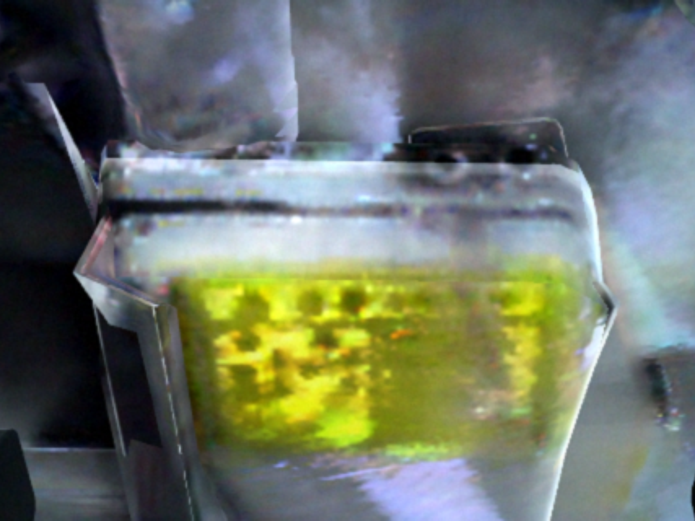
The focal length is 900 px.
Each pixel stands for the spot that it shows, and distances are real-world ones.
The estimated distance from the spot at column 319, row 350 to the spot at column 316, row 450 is 0.8 inches.
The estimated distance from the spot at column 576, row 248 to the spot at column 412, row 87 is 1.2 inches.
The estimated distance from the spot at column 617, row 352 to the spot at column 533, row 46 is 2.6 inches.
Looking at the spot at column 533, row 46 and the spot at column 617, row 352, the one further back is the spot at column 617, row 352.
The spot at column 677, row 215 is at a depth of 5.1 inches.
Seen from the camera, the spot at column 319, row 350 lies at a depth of 4.7 inches.
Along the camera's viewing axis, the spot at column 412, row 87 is 4.5 inches out.
